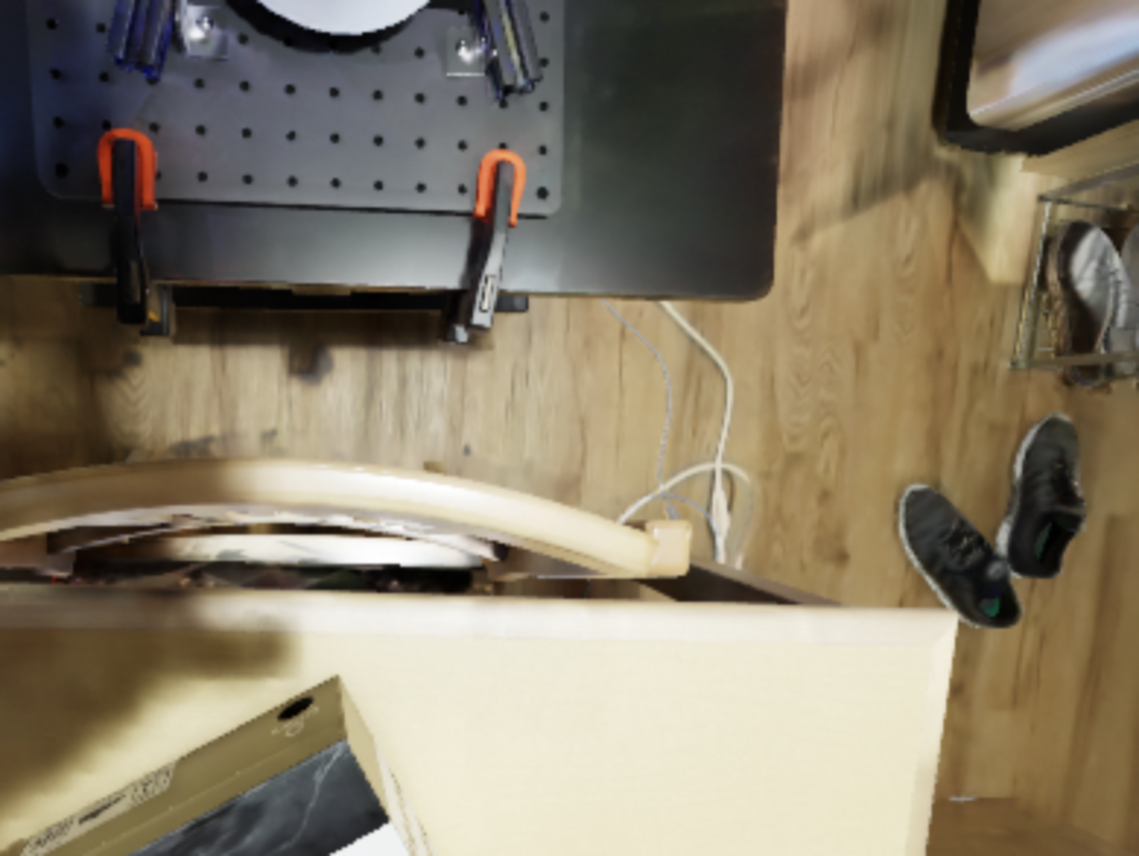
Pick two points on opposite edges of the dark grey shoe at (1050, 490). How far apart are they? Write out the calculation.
True size ≈ 28.9 cm
Edges: (1031, 577), (1067, 418)
Apparent size = √((1067 − 1031)² + (577 − 418)²) = 163 px
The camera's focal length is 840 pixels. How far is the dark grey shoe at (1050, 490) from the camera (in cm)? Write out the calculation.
Depth = focal length × true size ÷ apparent size = 840 × 28.9 ÷ 163 = 148.9 cm
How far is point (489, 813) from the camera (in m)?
0.597
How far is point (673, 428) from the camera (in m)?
1.405
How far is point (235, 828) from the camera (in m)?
0.435
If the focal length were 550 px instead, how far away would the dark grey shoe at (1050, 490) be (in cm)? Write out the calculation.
Depth = focal length × true size ÷ apparent size = 550 × 28.9 ÷ 163 = 97.5 cm
